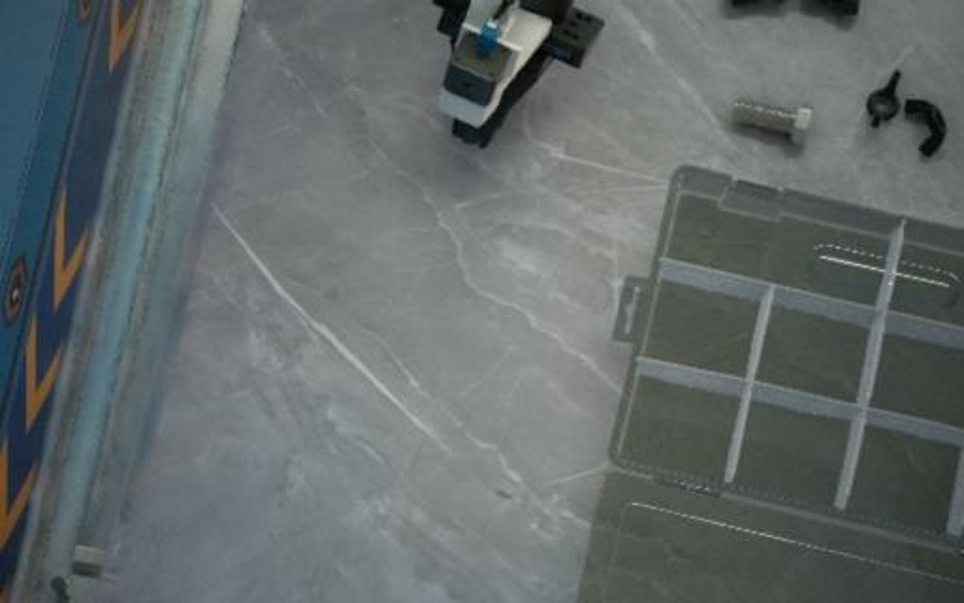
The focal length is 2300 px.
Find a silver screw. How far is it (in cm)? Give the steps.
Pixel: (787, 117)
Edges: (736, 107), (811, 125)
Size in pixels = √((811 − 736)² + (125 − 107)²) = 77 px
Actual size ≈ 5.1 cm
Depth = focal length × actual size / size in pixels = 2300 × 5.1 / 77 = 152.3 cm
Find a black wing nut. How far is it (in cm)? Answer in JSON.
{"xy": [936, 142], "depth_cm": 151.4}
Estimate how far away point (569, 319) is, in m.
1.51
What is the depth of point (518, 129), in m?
1.53
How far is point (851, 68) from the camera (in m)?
1.53
